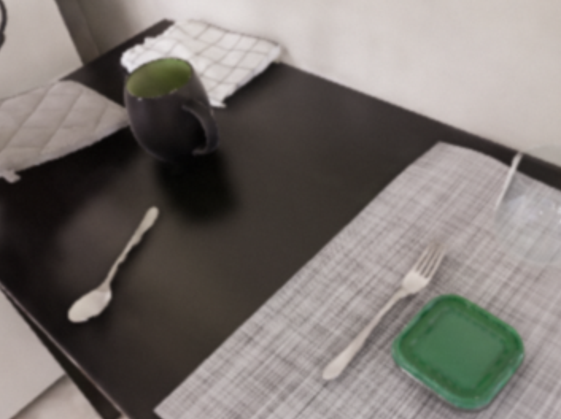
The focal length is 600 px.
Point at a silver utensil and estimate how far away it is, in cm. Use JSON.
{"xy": [97, 297], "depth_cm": 63.5}
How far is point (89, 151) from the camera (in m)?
0.83
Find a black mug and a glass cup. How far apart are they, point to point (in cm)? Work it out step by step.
Black mug: pixel (159, 124), depth ≈ 71.4 cm
Glass cup: pixel (555, 173), depth ≈ 56.9 cm
Gap across the image ≈ 40.9 cm
Depth gap = 71.4 - 56.9 = 14.5 cm
Straight-line distance = √(gap across the image² + depth gap²) = √(40.9² + 14.5²) = 43.4 cm
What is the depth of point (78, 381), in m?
1.21
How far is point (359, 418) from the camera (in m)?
0.50
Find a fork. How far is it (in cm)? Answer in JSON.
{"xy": [413, 286], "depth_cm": 58.4}
